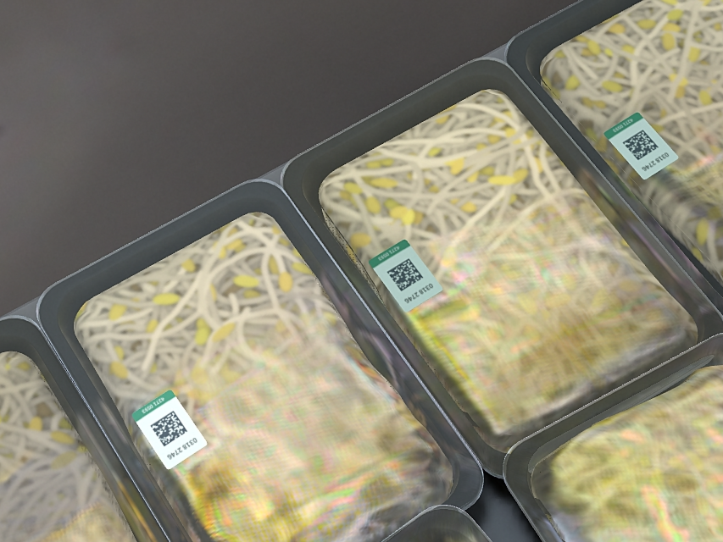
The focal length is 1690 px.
Q1. I'm trying to figure out if the point at (x=265, y=36) or the bean sprout box at (x=456, y=213) is closer to the camera. Which?
A1. bean sprout box at (x=456, y=213)

Q2. How far into the scene is the point at (x=40, y=263), counting from the camera? Use m. Digits only.
A2. 1.73

Q3. Along the viewing direction, how far away is the point at (x=275, y=102)? Use m. Digits only.
A3. 1.82

Q4. Distance of the point at (x=278, y=95) from the lens? Use m. Digits only.
A4. 1.82

Q5. What depth does the camera see the point at (x=274, y=100) at? Use m. Digits only.
A5. 1.82

Q6. which one is more distant the point at (x=74, y=88) or the point at (x=619, y=124)
A6. point at (x=74, y=88)

